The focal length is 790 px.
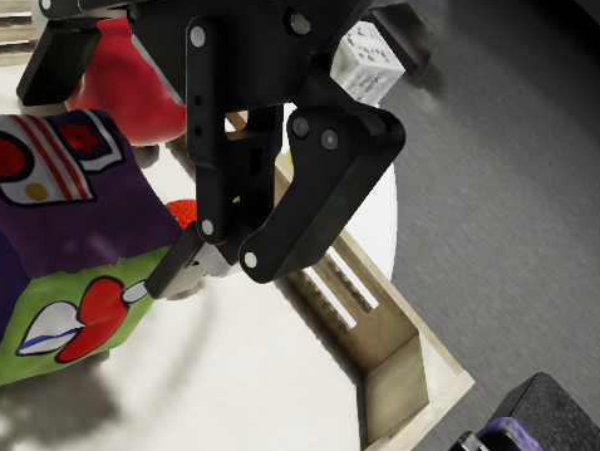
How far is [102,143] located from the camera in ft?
1.028

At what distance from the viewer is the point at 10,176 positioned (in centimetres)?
27.5

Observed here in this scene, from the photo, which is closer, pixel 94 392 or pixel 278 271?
pixel 278 271

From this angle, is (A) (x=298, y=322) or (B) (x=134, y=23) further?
(A) (x=298, y=322)

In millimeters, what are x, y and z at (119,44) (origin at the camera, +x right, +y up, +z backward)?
(-92, 92, -395)

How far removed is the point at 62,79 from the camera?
292 millimetres

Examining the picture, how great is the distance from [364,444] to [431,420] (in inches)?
2.01

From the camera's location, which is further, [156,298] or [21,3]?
[21,3]

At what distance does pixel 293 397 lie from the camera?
0.403 meters

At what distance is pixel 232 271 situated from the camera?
25.0 cm

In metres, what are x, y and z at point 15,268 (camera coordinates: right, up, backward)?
(-0.094, -0.014, -0.257)

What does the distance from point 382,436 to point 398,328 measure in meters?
0.057

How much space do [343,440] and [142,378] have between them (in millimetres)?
113

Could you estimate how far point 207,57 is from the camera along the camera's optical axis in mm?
221

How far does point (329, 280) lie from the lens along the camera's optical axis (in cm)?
44.0

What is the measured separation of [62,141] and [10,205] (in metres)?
0.043

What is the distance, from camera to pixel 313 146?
0.687ft
